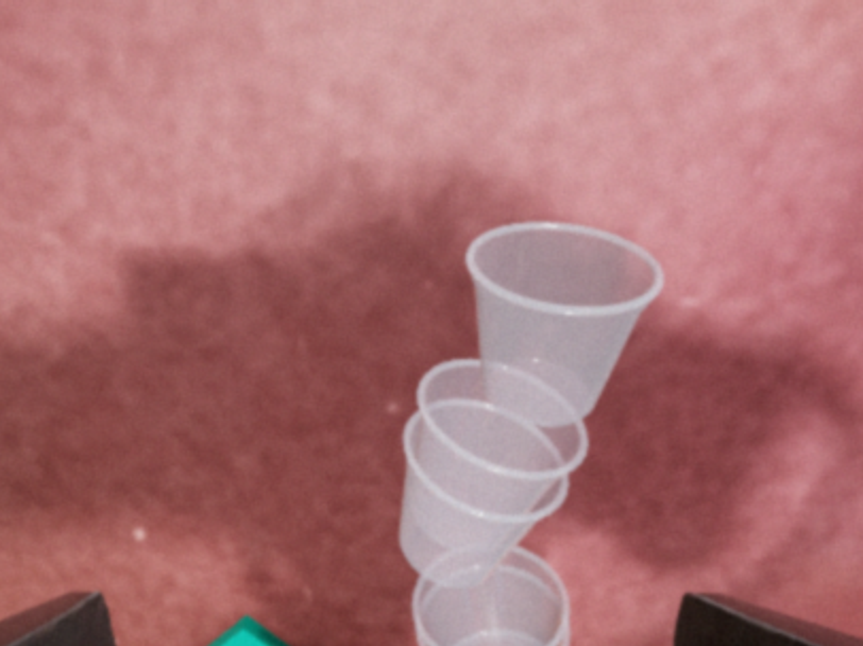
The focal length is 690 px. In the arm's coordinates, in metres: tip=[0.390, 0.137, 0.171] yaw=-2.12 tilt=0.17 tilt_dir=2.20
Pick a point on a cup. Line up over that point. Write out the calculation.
Cup: at (451, 557)
Going straight down, the gripper lands at: (393, 342)
Error right in the picture ≈ 0.016 m
Error up in the picture ≈ -0.043 m
Picture right, in the arm's axes = (cos(yaw), sin(yaw)) = (cos(-2.12), sin(-2.12)) = (-0.522, -0.853)
Picture up, in the arm's axes = (-sin(yaw), cos(yaw)) = (0.853, -0.522)
Move = error right × picture right + error up × picture up = 0.016 × (-0.522, -0.853) + (-0.043) × (0.853, -0.522) = (-0.045, 0.009) m
Target = tip + move = (0.390, 0.137) + (-0.045, 0.009) = (0.345, 0.146) m
Distance to move = √((-0.045)² + 0.009²) = 0.046 m
Already lined up (within 0.02 m)? 0.046 ≥ 0.02, so no
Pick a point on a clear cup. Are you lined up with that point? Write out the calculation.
Clear cup: at (574, 341)
Going straight down, the gripper lands at: (393, 342)
Error right in the picture ≈ 0.036 m
Error up in the picture ≈ 0.015 m
Picture right, in the arm's axes = (cos(yaw), sin(yaw)) = (cos(-2.12), sin(-2.12)) = (-0.522, -0.853)
Picture up, in the arm's axes = (-sin(yaw), cos(yaw)) = (0.853, -0.522)
Move = error right × picture right + error up × picture up = 0.036 × (-0.522, -0.853) + 0.015 × (0.853, -0.522) = (-0.006, -0.039) m
Target = tip + move = (0.390, 0.137) + (-0.006, -0.039) = (0.384, 0.098) m
Distance to move = √((-0.006)² + (-0.039)²) = 0.039 m
Lined up (within 0.02 m)? 0.039 ≥ 0.02, so no
